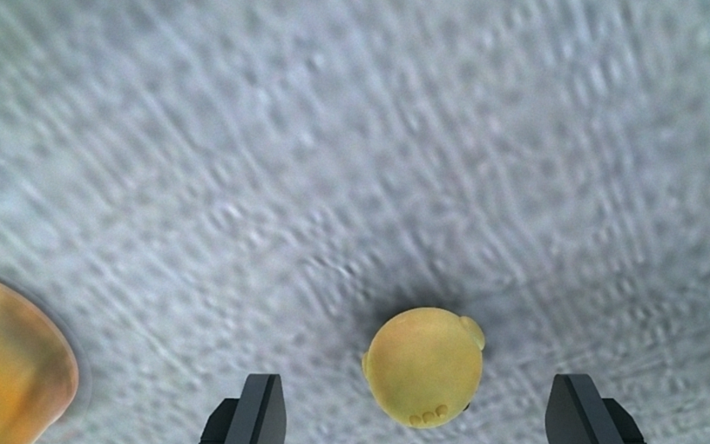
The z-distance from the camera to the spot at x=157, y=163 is 13 cm.
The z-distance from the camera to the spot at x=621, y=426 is 10 cm.
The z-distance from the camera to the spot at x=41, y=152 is 13 cm.
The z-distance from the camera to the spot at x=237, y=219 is 14 cm.
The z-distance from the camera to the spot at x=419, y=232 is 14 cm.
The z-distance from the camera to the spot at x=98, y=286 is 16 cm.
